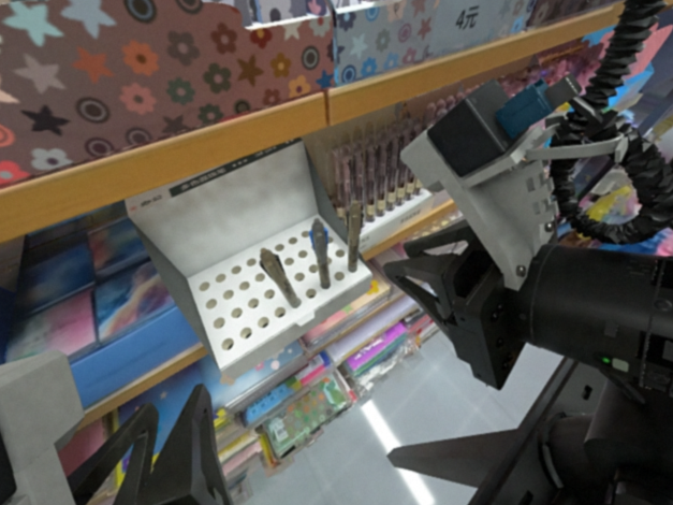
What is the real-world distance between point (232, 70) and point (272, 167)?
14.6cm

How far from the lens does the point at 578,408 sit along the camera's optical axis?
0.793 feet

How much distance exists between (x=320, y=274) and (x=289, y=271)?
0.06m

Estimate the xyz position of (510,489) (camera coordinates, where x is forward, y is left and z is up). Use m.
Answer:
(0.213, -0.131, -0.177)

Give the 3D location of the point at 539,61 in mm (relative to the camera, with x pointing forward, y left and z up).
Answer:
(466, -372, 354)

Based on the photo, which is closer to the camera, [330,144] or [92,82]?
[92,82]

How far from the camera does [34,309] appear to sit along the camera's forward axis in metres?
0.26

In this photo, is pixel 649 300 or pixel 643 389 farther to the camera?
pixel 643 389

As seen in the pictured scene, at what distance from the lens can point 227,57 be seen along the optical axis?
0.13 m

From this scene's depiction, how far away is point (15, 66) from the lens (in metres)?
0.10

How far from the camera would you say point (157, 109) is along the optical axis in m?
0.13

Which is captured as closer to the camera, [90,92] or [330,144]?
[90,92]

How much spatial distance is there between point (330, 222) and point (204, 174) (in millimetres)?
153

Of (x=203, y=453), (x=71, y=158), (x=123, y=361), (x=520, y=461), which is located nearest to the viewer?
(x=71, y=158)

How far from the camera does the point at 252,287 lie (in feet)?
0.98

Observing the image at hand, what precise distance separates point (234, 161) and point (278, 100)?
0.12m

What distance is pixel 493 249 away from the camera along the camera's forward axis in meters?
0.13

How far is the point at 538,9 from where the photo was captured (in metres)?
0.23

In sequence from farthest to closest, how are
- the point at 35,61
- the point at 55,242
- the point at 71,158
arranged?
the point at 55,242 > the point at 71,158 > the point at 35,61

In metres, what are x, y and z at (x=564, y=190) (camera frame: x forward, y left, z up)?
(0.134, -0.116, 0.033)

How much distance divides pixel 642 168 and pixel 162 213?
0.31m

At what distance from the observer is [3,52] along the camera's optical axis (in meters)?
0.09

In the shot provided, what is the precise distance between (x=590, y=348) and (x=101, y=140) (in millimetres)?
246
